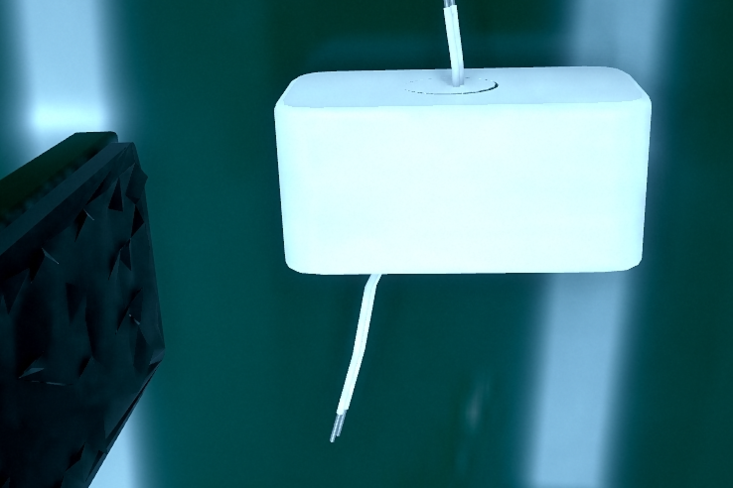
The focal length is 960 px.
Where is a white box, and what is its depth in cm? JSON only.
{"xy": [554, 166], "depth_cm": 9.6}
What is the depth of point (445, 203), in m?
0.10
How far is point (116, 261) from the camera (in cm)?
8.1
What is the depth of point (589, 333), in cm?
12.6
